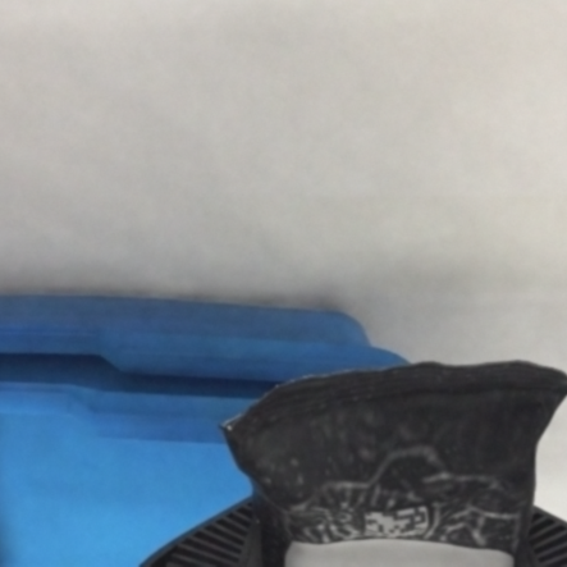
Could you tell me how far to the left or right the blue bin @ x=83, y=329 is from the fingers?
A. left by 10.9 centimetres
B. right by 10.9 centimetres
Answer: A
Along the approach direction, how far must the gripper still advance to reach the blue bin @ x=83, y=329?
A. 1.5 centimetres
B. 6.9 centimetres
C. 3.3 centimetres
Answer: B
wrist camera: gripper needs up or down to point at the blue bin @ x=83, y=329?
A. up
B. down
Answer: A
